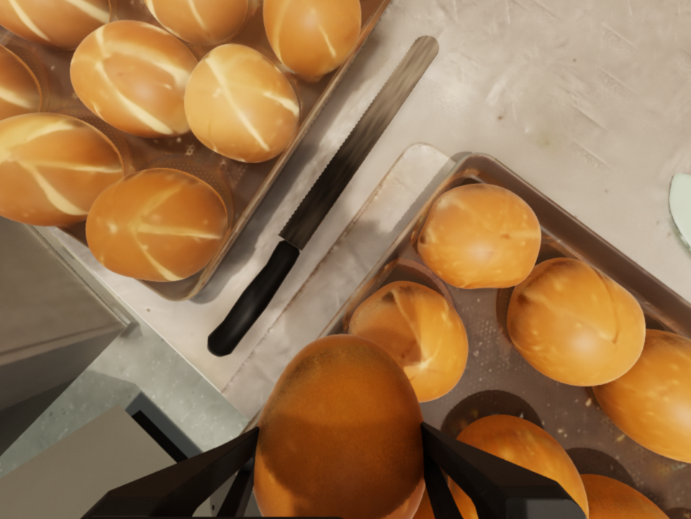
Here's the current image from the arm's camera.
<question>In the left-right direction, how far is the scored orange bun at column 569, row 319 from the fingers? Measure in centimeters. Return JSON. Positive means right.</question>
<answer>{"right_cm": 17.6}</answer>
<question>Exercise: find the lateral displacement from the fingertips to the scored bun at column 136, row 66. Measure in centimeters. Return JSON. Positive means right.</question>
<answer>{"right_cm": -17.5}</answer>
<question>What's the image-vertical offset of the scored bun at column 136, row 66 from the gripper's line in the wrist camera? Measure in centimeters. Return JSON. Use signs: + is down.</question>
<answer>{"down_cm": -25.6}</answer>
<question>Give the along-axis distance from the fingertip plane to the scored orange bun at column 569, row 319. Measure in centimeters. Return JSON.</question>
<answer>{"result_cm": 5.1}</answer>
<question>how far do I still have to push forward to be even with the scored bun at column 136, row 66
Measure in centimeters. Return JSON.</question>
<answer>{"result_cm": 4.8}</answer>
